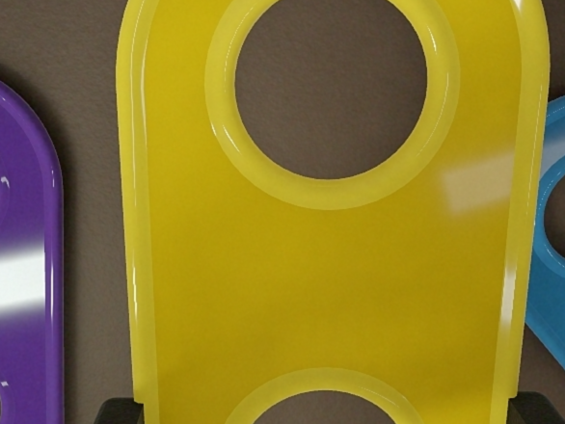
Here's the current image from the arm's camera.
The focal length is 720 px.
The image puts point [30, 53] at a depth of 14.8 centimeters.
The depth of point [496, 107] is 8.8 centimeters.
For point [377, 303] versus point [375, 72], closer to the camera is point [377, 303].
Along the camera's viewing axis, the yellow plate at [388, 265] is 9.2 centimeters out.
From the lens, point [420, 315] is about 9.4 centimeters away.
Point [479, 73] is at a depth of 8.7 centimeters.
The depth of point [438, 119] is 8.7 centimeters.
